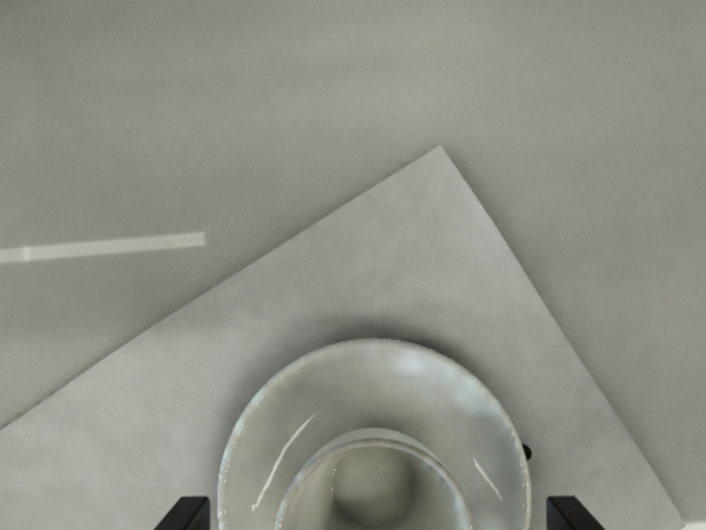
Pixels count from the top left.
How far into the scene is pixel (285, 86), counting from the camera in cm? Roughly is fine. 23
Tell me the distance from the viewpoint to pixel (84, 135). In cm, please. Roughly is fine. 23
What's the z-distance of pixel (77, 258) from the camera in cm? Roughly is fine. 23
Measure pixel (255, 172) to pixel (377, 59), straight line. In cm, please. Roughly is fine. 7
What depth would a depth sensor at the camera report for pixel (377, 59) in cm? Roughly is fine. 23
